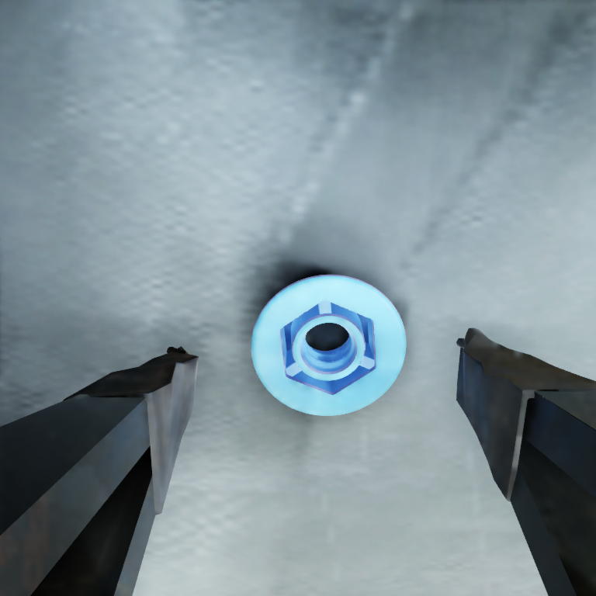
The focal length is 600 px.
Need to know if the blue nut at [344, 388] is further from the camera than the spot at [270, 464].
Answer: no
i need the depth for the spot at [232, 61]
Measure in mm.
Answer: approx. 125 millimeters
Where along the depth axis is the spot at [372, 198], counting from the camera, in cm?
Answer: approx. 13.6 centimeters
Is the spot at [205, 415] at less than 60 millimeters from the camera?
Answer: no
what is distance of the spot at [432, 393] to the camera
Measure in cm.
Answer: approx. 15.4 centimeters
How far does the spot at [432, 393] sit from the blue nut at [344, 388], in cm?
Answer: approx. 2.8 centimeters
